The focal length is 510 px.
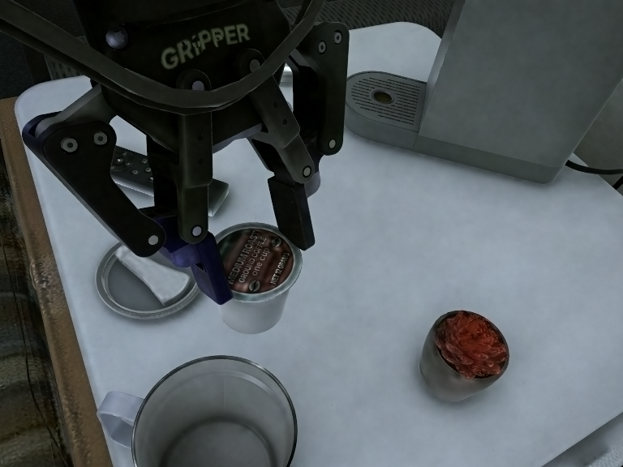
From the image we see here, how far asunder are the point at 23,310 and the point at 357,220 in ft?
1.112

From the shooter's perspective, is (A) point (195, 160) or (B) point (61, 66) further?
(B) point (61, 66)

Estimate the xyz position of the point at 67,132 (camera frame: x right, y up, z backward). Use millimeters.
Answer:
(-78, 32, -165)

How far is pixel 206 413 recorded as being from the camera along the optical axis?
1.212 ft

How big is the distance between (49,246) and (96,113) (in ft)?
1.252

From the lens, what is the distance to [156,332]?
42.2 cm

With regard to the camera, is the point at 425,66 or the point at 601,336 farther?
the point at 425,66

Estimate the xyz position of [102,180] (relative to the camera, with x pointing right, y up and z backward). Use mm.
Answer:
(-72, 18, -177)

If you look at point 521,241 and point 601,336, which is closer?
point 601,336

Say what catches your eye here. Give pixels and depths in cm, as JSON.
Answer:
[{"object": "red-topped cup", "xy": [448, 354], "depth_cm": 38.2}, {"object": "power cord", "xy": [612, 170], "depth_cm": 60.0}]

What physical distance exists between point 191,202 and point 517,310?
1.236ft

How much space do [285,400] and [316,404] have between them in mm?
106

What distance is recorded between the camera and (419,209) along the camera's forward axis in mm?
549

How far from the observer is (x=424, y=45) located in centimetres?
77.0

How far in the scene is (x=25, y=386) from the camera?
1.443 feet

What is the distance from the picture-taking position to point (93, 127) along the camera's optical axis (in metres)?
0.169

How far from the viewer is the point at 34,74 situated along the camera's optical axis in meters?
1.032

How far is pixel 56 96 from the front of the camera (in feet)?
1.959
